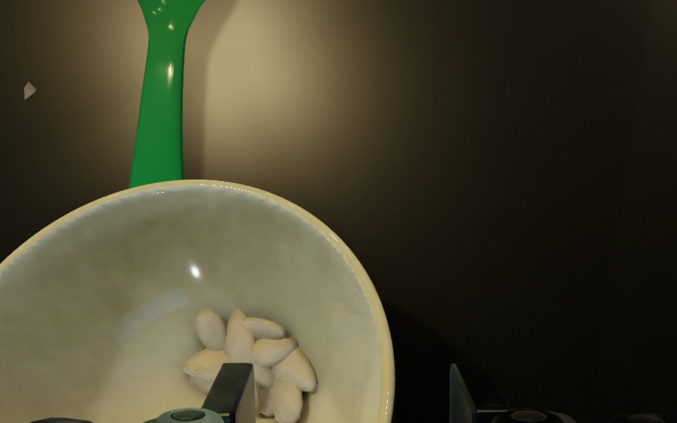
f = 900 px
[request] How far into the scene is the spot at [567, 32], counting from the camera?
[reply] That's 26.8 cm.
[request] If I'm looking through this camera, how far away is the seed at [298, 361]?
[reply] It's roughly 24.7 cm from the lens.
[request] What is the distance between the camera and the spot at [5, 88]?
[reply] 31.0 cm or so.
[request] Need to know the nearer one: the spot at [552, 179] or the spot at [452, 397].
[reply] The closer one is the spot at [452, 397].
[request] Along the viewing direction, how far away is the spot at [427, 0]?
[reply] Around 28.0 cm.
